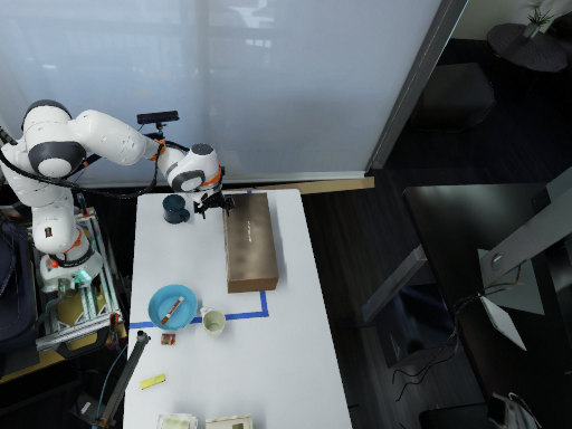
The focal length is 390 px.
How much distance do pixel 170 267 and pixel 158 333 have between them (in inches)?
10.67

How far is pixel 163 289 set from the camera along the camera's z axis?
1.472 meters

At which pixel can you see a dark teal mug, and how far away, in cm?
(178, 202), 166.9 cm

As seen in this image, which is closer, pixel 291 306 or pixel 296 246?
pixel 291 306

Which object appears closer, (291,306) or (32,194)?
(32,194)

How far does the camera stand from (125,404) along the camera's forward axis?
4.233 ft

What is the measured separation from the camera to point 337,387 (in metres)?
1.424

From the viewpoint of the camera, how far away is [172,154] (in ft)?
4.172

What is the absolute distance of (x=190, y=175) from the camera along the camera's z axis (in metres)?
1.232

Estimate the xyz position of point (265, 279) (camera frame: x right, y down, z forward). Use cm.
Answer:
(-8.0, 25.3, 150.3)

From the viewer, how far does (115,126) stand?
1.001 metres

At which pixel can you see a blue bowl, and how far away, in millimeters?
(178, 317), 1478 millimeters

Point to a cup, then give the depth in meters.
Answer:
(216, 324), 1.483 meters

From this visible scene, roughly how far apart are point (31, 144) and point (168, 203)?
764 mm

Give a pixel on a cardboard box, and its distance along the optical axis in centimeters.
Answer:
[259,270], 150.5 centimeters

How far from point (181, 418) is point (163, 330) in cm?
35.9

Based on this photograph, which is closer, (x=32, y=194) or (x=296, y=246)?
(x=32, y=194)

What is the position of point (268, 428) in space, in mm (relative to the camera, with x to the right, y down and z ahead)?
(-59, 724, 1314)

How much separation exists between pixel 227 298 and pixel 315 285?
37.3cm

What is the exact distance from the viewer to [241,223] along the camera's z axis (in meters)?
1.619

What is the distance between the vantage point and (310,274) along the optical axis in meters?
1.670
